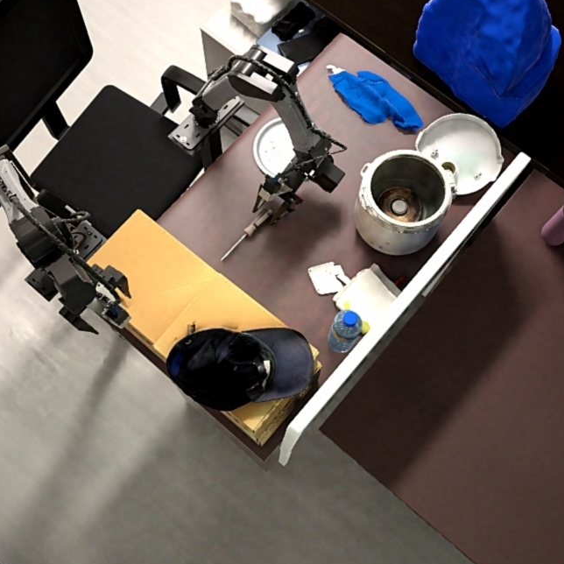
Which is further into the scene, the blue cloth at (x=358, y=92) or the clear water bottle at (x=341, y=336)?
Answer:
The blue cloth.
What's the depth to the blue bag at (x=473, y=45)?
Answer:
Approximately 173cm.
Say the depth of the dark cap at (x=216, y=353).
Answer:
Approximately 146cm.
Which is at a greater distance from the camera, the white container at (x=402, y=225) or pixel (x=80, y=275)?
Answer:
The white container at (x=402, y=225).
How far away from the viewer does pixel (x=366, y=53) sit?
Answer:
Approximately 200cm.
